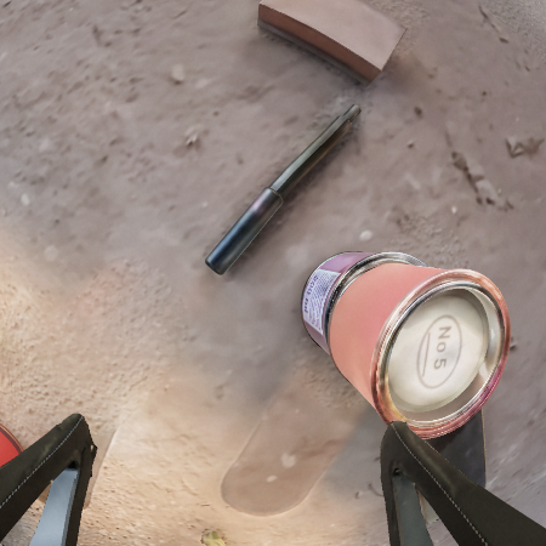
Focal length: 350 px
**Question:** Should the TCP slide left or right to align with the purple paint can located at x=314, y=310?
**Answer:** right

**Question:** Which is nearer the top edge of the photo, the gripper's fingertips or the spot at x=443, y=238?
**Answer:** the spot at x=443, y=238

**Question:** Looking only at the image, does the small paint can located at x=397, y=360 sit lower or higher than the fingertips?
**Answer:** higher

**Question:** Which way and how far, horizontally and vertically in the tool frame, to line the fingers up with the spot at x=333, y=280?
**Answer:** right 5.5 centimetres and down 1.1 centimetres

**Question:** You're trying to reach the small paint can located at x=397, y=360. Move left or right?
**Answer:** right

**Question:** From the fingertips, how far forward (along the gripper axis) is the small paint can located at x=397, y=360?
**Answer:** 4.6 centimetres

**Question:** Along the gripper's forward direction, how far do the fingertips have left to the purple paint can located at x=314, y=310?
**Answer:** 12.5 centimetres

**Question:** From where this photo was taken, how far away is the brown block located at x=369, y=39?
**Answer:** 21.0 centimetres

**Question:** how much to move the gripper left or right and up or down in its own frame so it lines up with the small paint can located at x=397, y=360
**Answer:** right 6.9 centimetres and down 1.1 centimetres

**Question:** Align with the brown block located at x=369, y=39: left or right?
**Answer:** right

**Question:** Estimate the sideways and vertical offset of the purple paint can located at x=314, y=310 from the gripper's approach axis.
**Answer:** right 4.7 centimetres and down 3.5 centimetres

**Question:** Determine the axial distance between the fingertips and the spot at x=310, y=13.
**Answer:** 20.9 centimetres

